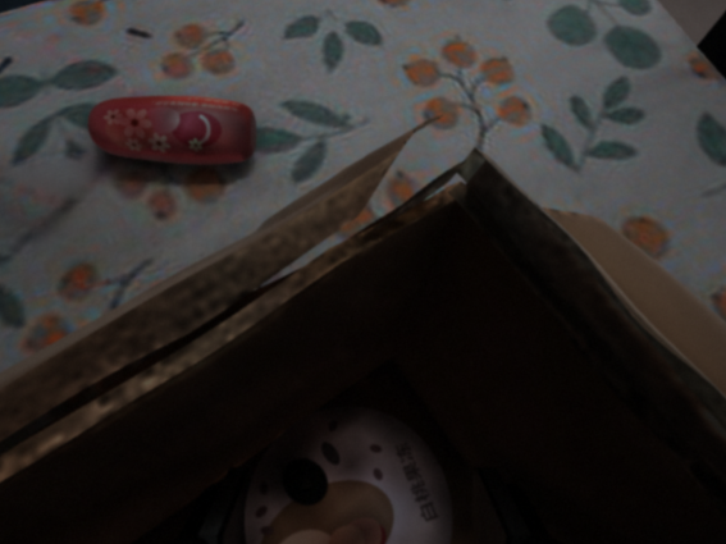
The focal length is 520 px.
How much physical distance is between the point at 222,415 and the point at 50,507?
0.133 ft

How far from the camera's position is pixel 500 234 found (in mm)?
104

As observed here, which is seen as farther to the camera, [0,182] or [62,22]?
[62,22]

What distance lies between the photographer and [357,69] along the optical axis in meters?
0.304

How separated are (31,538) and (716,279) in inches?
11.67

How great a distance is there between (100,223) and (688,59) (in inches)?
13.70

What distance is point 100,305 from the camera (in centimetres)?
24.9

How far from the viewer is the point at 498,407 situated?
14.5cm

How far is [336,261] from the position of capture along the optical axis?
0.088 metres

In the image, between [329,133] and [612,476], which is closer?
[612,476]

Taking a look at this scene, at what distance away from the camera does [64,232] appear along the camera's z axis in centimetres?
26.2

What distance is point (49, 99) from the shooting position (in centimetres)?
29.1

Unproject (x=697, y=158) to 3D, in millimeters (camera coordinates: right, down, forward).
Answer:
(184, -63, 288)

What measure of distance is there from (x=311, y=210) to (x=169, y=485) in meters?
0.125

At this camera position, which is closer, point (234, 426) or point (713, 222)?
point (234, 426)

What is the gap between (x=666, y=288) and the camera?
18.6cm

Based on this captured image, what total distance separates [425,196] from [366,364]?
12.6 cm

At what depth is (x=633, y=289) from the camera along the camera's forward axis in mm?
159

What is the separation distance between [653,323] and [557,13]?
0.251 m

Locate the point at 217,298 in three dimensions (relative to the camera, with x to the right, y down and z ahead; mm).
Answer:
(-24, 4, 83)

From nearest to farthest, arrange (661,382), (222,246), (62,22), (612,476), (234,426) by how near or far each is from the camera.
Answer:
(661,382), (612,476), (234,426), (222,246), (62,22)

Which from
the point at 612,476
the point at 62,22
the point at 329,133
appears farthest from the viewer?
the point at 62,22

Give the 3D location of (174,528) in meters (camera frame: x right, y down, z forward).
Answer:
(-0.076, 0.104, 0.210)
